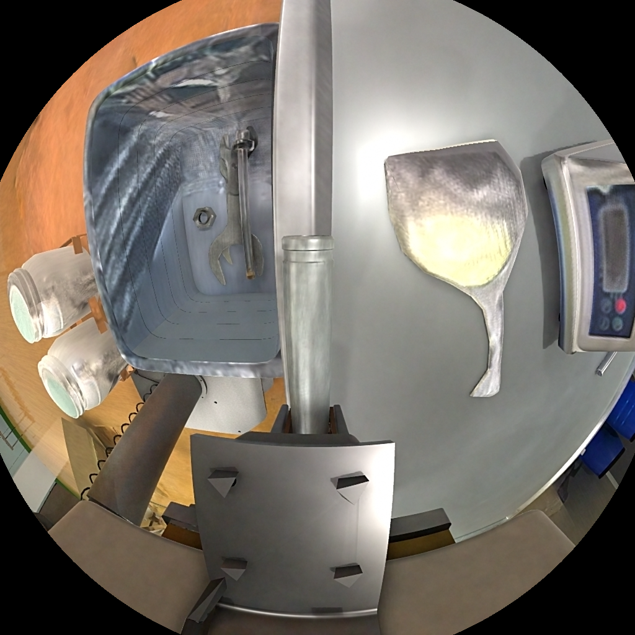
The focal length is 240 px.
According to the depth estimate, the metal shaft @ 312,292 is 3 in from the camera.
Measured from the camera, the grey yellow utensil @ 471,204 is 5 in away.
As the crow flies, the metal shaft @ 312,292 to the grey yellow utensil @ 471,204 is 5 in.
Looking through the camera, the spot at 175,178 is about 16 in away.
